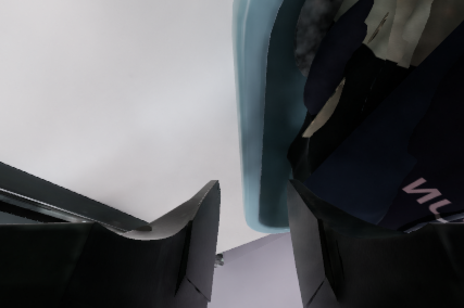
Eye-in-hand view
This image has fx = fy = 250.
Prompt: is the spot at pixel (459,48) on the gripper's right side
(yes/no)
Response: Yes

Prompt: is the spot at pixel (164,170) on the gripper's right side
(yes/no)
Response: No

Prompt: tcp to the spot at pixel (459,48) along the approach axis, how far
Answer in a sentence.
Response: Counting only the direction the gripper points, the spot at pixel (459,48) is ahead of the jaw tips by 2.2 cm.

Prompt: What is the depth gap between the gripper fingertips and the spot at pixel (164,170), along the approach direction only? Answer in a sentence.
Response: Counting only the direction the gripper points, the spot at pixel (164,170) is ahead of the jaw tips by 7.9 cm.

